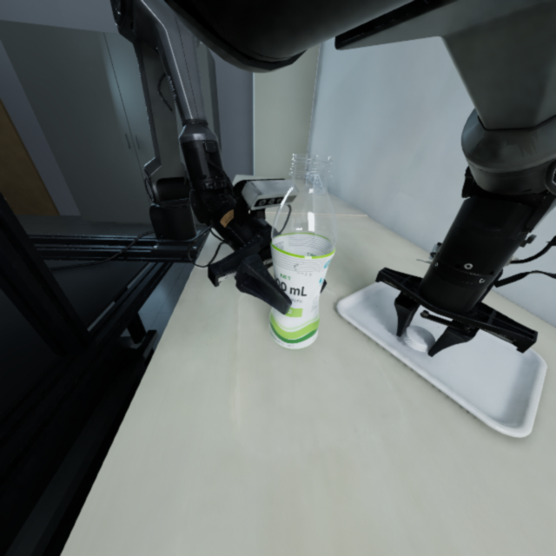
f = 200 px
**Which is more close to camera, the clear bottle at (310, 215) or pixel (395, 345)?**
The clear bottle at (310, 215).

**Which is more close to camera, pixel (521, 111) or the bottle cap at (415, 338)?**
Pixel (521, 111).

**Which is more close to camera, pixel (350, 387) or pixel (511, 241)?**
Pixel (511, 241).

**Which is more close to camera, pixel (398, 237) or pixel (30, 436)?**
Pixel (30, 436).

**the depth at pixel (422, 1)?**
Approximately 6.3 centimetres.

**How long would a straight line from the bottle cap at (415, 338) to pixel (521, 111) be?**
Approximately 27.6 centimetres.

